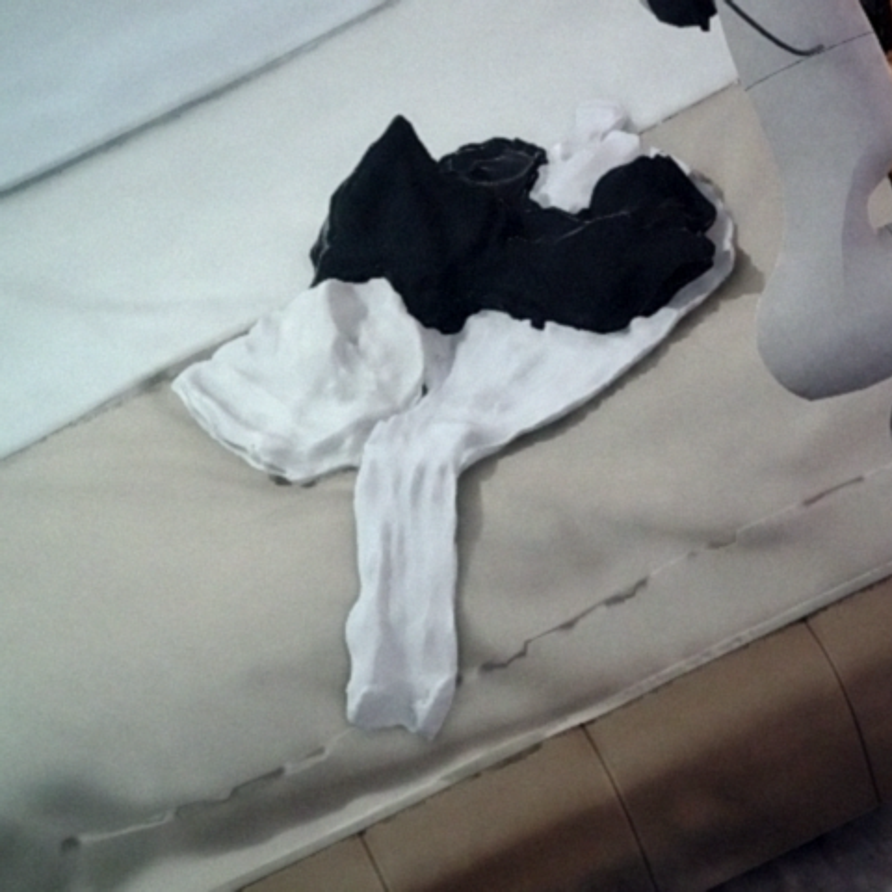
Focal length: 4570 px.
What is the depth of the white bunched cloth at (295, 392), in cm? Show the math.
True size: about 21.3 cm
Endpoints: (238, 455), (392, 287)
Size in the image = sqrt((392 - 238)^2 + (455 - 287)^2) = 228 px
Depth = focal length * true size / size in the image = 4570 * 21.3 / 228 = 426.9 cm
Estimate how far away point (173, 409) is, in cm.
434.3
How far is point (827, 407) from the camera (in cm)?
415.0
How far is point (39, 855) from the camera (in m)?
4.089
